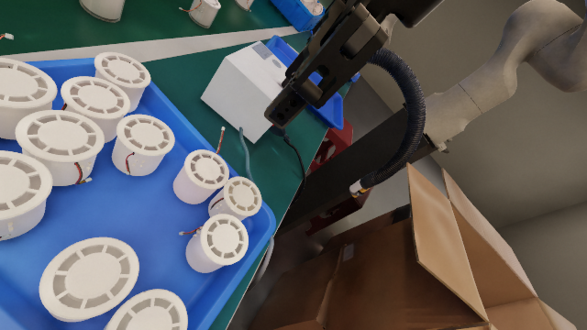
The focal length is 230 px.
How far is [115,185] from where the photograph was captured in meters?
0.26

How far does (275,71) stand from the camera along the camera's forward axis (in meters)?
0.46

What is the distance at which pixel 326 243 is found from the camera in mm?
1556

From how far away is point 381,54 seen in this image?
36.5 cm

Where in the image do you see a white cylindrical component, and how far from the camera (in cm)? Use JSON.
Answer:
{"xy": [202, 170], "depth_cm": 28.5}

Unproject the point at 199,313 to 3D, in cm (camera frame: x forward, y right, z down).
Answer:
(23.7, -9.6, 15.2)

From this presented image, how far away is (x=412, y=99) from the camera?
0.38 m

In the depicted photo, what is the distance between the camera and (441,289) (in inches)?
20.16

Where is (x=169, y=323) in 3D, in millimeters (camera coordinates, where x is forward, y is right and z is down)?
(189, -101, 129)

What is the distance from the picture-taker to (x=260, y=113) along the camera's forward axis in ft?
1.35

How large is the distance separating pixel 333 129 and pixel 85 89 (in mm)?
1377

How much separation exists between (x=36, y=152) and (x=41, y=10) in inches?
11.29

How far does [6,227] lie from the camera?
17.6cm

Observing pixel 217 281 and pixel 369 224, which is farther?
pixel 369 224

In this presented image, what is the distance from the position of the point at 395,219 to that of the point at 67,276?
3.977ft

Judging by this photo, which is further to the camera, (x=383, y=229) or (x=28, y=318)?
(x=383, y=229)

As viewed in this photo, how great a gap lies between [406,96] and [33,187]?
0.46 meters

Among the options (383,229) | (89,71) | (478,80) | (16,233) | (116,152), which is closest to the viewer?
(16,233)
